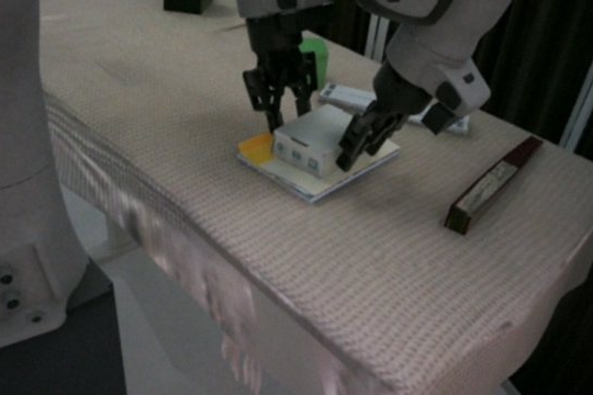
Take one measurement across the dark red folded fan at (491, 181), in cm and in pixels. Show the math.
Actual span ~ 3.8 cm
Endpoints: (483, 174), (503, 192)
Apparent span = sqrt((503 - 483)**2 + (192 - 174)**2) = 27 px
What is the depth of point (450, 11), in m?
0.58
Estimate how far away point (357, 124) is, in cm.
67.9
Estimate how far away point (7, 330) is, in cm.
50.9
